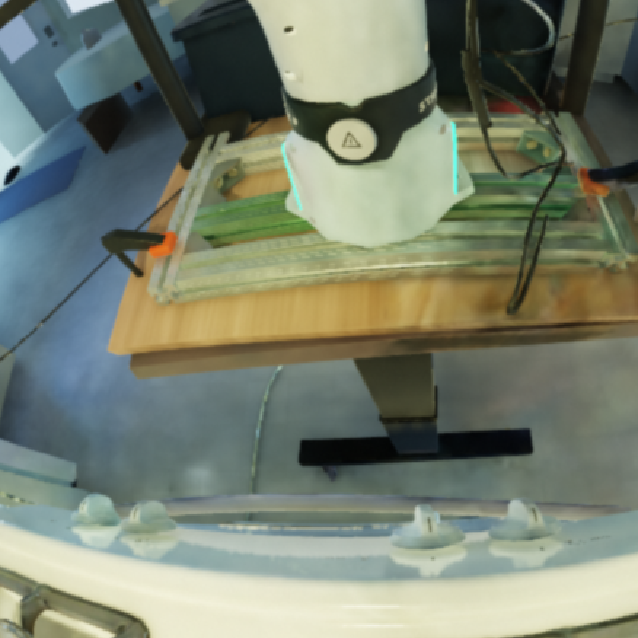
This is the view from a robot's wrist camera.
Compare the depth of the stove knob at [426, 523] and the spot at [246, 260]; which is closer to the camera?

The stove knob at [426, 523].

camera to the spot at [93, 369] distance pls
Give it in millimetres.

1612 mm.

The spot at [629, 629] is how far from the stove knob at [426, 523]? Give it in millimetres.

156 mm.

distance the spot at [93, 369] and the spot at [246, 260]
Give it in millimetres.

1562 mm.

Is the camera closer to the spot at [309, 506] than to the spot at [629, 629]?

No.

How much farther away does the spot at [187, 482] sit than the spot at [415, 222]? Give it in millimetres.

892 mm.

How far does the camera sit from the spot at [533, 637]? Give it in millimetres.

150 mm.

